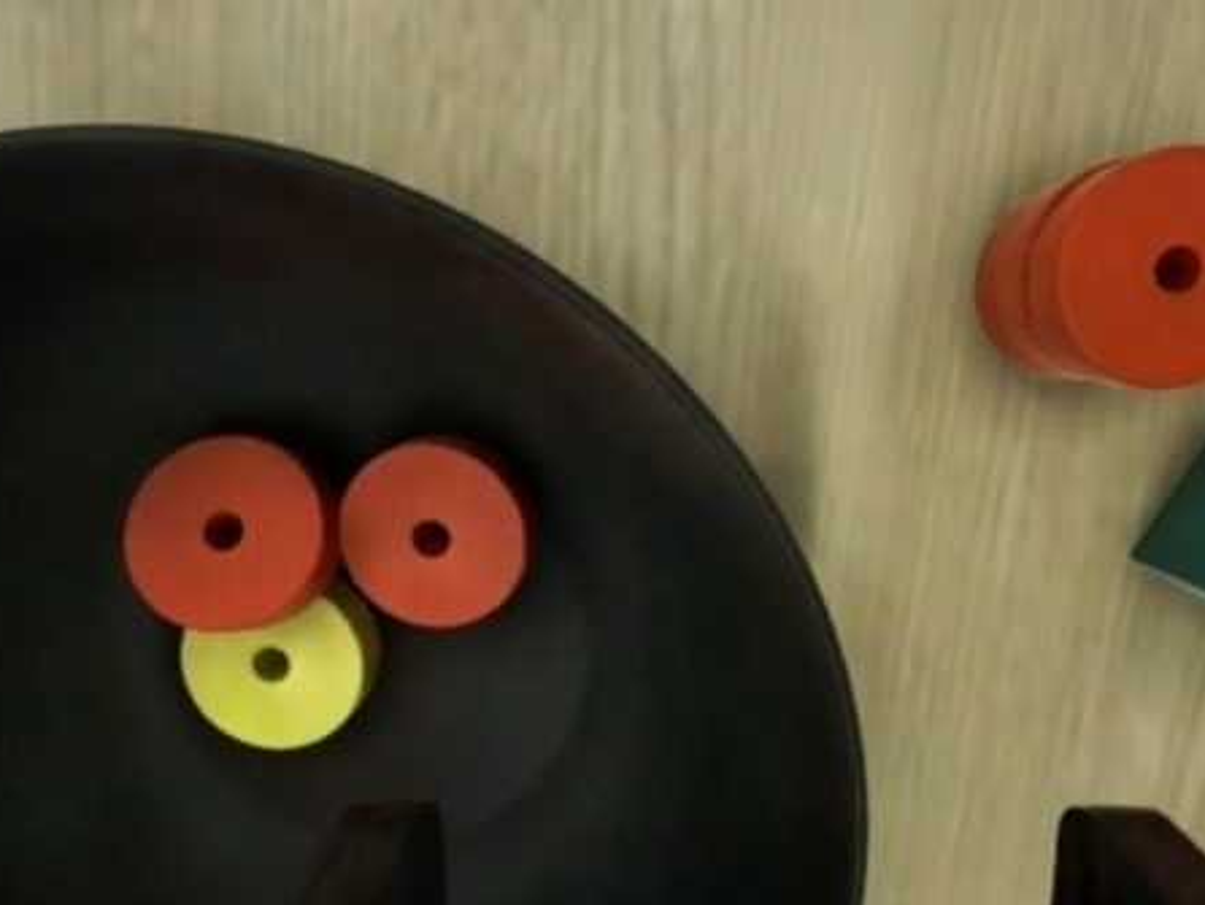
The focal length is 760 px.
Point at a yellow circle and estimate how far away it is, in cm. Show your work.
Location: (344, 625)
Edges: (197, 705), (377, 639)
Size in the image = √((377 - 197)² + (705 - 639)²) = 192 px
Physical size ≈ 3.6 cm
Depth = focal length × physical size / size in the image = 760 × 3.6 / 192 = 14.2 cm
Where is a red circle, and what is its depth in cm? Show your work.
Location: (287, 563)
Edges: (124, 533), (337, 533)
Size in the image = 337 - 124 = 213 px
Physical size ≈ 3.7 cm
Depth = focal length × physical size / size in the image = 760 × 3.7 / 213 = 13.2 cm
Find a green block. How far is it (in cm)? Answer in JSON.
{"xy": [1190, 536], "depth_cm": 14.1}
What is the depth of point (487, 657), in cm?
15.7
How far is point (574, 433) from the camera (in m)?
0.14
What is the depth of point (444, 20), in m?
0.14
